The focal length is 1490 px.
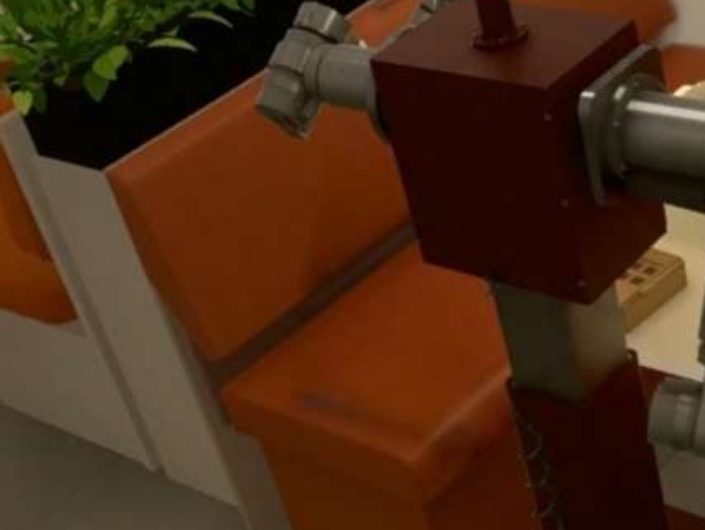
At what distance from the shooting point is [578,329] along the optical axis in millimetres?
1852

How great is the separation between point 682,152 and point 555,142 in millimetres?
141

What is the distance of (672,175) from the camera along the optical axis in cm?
162.0

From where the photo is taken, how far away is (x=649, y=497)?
6.734 ft

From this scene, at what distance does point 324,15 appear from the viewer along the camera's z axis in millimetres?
1985

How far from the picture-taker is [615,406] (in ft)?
6.351

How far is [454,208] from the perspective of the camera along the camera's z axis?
5.921 ft

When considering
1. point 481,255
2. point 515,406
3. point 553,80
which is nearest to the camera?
point 553,80

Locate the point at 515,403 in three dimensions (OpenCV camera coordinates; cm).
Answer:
(21.7, 18.5, 197.4)

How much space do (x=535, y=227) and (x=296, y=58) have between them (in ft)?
1.431

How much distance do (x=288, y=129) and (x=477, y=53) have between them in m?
0.395

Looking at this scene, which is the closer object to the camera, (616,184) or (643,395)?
(616,184)

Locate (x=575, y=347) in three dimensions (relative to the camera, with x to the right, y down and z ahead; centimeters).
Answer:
(27.9, 10.3, 185.6)

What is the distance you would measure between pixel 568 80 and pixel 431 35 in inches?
8.88

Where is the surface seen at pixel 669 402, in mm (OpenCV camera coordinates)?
(336, 145, 1555)

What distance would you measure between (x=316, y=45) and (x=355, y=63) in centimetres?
10.1

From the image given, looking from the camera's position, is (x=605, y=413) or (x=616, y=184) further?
(x=605, y=413)

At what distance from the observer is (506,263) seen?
70.65 inches

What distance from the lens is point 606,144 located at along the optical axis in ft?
5.305

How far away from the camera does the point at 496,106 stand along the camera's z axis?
1656 millimetres

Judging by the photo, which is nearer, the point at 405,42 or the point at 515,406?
the point at 405,42

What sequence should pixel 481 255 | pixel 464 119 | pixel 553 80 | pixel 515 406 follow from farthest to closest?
pixel 515 406 > pixel 481 255 > pixel 464 119 > pixel 553 80

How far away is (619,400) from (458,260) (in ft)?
0.988
